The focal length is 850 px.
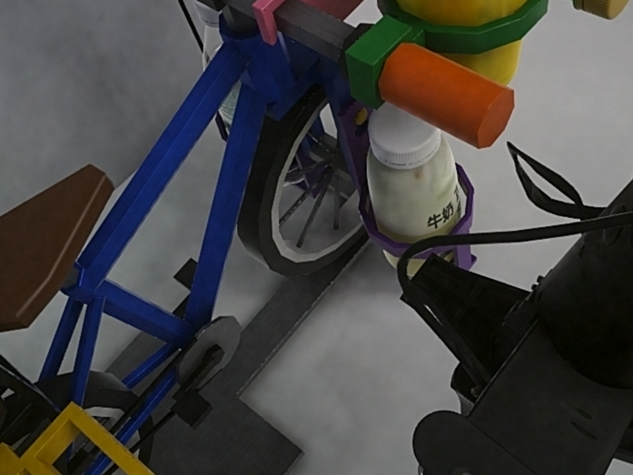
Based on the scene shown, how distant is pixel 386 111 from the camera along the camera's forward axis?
1.560 ft

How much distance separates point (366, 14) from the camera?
77.0cm

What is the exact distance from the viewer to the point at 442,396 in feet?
1.92

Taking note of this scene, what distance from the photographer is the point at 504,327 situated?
14.34 inches

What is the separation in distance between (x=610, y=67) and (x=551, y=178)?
0.41 m

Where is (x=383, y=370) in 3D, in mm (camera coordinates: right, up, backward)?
(48, -94, -604)

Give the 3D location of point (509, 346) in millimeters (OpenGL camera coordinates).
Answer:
(79, -45, -350)

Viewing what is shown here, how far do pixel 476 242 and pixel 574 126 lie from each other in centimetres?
43.6

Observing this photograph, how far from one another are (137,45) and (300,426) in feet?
1.03

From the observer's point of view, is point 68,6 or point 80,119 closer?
point 68,6

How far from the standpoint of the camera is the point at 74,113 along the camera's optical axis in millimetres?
650

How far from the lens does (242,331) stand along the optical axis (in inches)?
24.84

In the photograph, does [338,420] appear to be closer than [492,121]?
No

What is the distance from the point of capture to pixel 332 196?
683 mm

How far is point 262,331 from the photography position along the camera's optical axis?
62.8cm

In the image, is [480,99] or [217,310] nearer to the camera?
[480,99]
